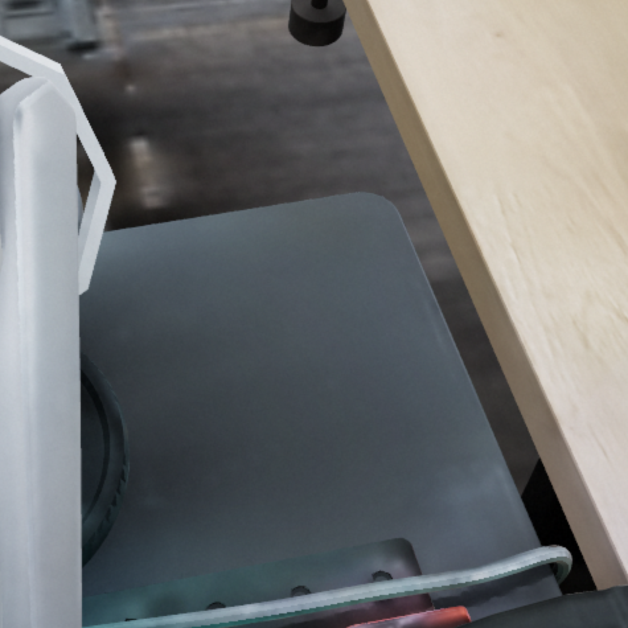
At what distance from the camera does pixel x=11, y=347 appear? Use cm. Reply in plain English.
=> Somewhere near 20.5 centimetres.
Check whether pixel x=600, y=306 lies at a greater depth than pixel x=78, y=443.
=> Yes.
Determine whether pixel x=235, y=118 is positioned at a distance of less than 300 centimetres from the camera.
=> Yes.
